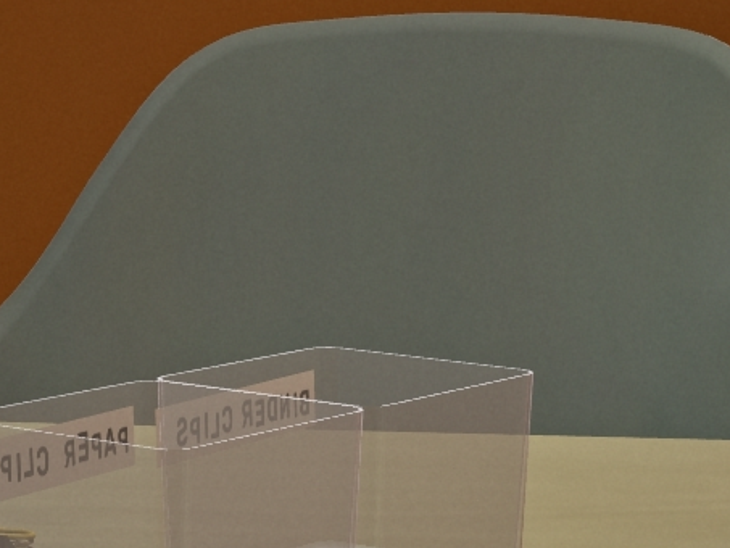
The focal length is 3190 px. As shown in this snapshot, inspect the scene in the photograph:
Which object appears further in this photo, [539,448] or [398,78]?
[398,78]

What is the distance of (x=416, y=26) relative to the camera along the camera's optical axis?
6.028 feet

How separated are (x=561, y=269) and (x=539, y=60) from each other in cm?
12.2

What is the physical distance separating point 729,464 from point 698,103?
2.663 feet

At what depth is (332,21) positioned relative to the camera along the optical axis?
1.853 m

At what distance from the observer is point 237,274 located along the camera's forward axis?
1827 millimetres

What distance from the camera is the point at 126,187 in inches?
71.45

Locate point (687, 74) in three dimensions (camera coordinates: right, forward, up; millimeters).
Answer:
(180, 1789, 111)

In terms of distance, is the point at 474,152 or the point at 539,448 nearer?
the point at 539,448

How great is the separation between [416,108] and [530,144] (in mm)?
70

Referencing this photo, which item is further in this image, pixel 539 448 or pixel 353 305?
pixel 353 305

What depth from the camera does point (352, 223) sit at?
5.993ft

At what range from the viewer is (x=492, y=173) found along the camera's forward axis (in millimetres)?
1814

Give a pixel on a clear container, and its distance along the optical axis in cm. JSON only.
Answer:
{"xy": [213, 476], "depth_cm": 70.6}

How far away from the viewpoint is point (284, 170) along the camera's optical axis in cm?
183.7

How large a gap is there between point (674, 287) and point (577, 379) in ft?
0.244

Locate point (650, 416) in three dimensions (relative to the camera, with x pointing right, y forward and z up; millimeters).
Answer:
(157, 1762, -79)

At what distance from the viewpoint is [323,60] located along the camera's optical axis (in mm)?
1844
